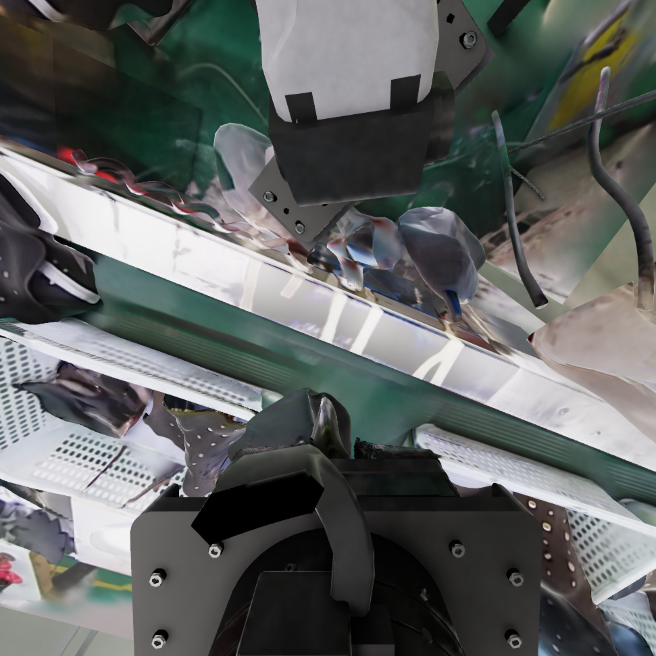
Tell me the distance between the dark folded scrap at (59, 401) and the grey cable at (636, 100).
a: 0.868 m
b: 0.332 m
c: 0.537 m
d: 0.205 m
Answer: a
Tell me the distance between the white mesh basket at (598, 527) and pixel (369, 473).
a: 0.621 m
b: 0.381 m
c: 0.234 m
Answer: a
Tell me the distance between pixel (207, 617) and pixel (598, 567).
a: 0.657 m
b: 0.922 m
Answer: a
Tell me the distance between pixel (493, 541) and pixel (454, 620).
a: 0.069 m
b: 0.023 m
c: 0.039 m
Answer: b
